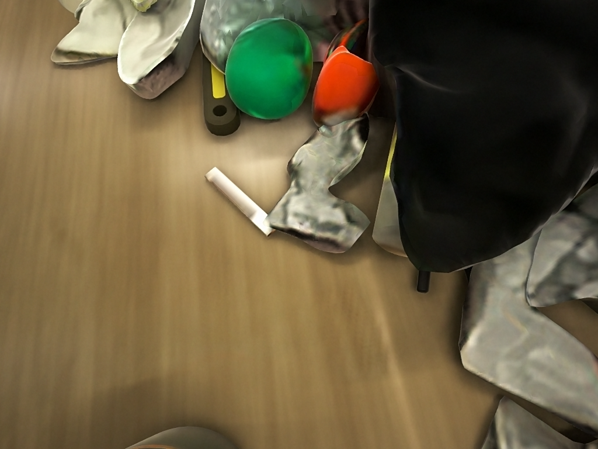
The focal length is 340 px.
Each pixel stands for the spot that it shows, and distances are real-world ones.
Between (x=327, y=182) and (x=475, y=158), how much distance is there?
8.6 cm

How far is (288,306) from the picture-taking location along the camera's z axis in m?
0.20

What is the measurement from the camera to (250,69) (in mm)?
215

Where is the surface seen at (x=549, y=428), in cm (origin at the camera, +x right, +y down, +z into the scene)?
(12.4, 10.1, 17.0)

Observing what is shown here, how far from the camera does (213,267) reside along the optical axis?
213 millimetres

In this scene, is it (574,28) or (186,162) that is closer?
(574,28)

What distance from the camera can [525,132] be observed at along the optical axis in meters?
0.16

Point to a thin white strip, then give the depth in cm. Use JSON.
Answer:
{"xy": [225, 185], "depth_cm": 23.0}

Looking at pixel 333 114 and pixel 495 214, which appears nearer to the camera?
pixel 495 214

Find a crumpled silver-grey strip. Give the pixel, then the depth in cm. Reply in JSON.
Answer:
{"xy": [303, 207], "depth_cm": 21.4}

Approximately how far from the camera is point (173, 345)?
196mm

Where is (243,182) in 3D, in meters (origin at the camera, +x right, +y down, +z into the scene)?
(-0.038, -0.029, 0.236)

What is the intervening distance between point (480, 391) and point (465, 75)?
0.546ft

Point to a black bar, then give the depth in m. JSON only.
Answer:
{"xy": [422, 279], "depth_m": 0.201}

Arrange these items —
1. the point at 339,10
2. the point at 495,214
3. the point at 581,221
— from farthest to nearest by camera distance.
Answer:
the point at 339,10 > the point at 581,221 > the point at 495,214

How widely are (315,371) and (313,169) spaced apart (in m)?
0.12

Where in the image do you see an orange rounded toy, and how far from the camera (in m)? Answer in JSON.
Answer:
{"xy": [339, 93], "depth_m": 0.210}

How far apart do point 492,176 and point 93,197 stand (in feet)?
0.80

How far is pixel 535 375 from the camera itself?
0.18m

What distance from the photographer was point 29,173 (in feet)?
0.79

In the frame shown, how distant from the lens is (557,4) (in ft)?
0.58
